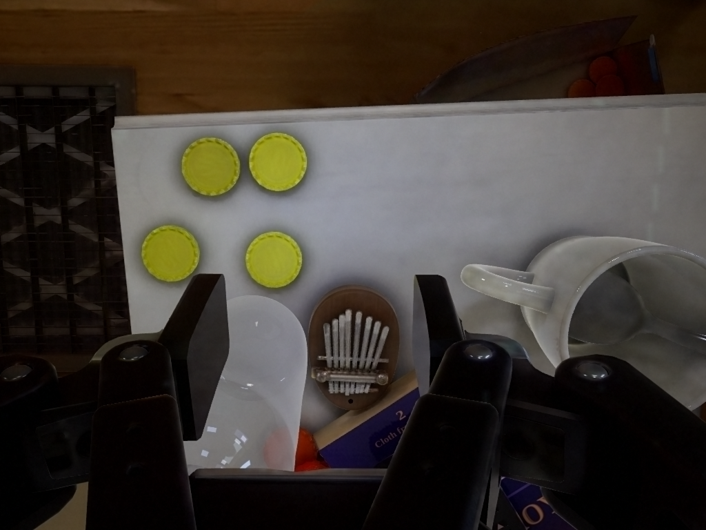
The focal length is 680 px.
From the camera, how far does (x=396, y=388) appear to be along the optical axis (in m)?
0.39

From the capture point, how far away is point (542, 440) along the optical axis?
4.49 inches

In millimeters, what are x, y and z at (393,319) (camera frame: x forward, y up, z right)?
(382, -31, 23)

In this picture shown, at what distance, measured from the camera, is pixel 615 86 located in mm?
801

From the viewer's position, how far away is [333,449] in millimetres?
382

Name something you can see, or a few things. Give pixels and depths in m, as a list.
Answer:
- brown kalimba (349, 373): 0.378 m
- yellow disc (164, 251): 0.384 m

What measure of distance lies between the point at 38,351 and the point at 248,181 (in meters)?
0.80

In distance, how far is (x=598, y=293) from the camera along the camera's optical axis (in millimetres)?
370

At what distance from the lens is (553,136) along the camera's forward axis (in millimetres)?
383

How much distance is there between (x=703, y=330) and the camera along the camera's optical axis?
1.072 ft

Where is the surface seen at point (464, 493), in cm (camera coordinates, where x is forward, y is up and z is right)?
(7.9, -2.7, 1.3)

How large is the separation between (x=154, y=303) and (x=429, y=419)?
32.6 cm

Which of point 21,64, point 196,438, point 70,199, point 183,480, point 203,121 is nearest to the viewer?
point 183,480

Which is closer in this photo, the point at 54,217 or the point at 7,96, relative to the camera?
the point at 7,96

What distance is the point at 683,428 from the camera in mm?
98

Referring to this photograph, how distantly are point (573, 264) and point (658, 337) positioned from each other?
80mm

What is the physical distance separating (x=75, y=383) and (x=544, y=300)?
24.1 cm
